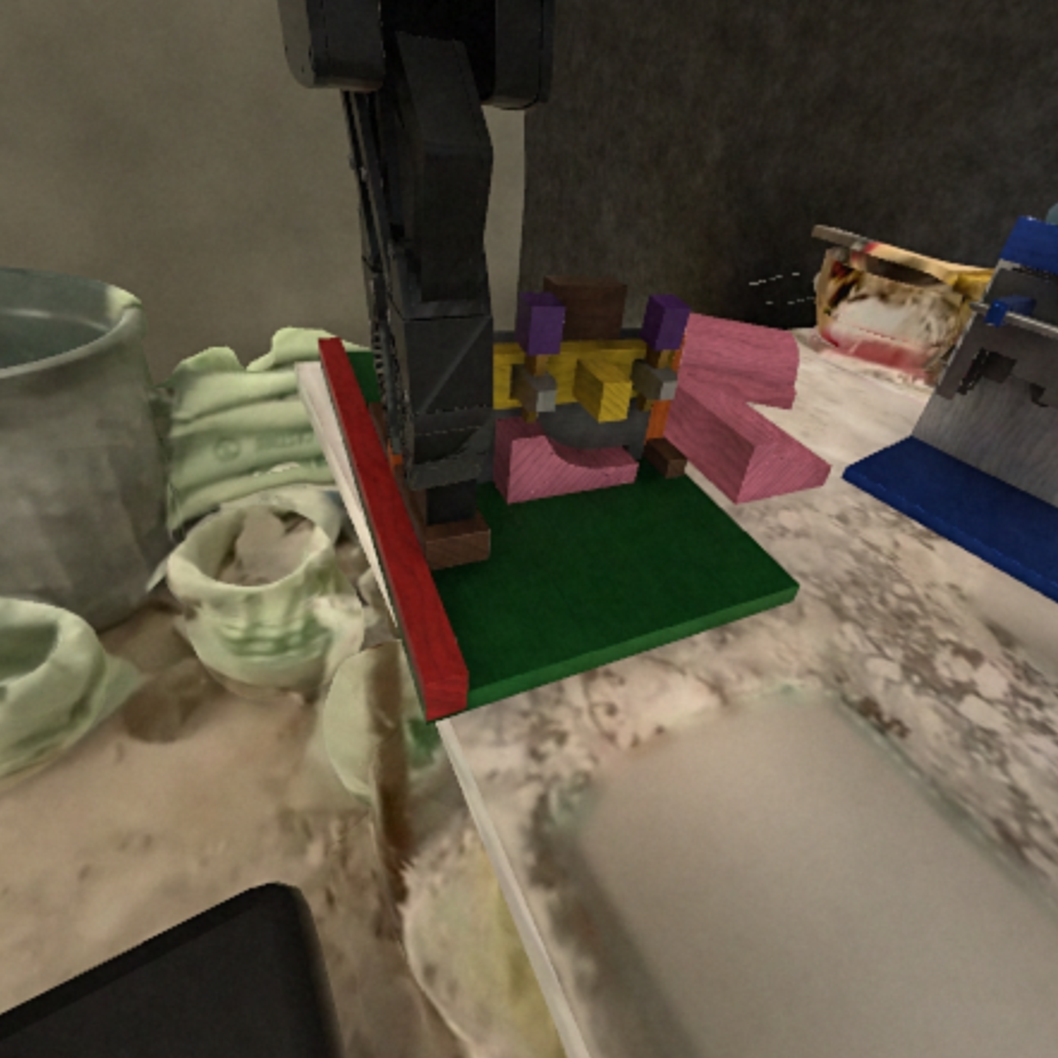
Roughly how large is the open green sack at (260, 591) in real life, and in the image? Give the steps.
True span ~ 34.4 cm
Endpoints: (222, 514), (310, 691)
Apparent span = sqrt((310 - 222)**2 + (691 - 514)**2) = 198 px
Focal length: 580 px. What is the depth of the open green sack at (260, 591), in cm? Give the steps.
Depth = focal length * true span / apparent span = 580 * 34.4 / 198 = 100.8 cm
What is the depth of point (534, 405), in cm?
23.5
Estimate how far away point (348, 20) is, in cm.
11.7
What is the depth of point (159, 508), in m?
1.060
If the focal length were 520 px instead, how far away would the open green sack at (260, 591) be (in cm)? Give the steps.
Depth = focal length * true span / apparent span = 520 * 34.4 / 198 = 90.3 cm
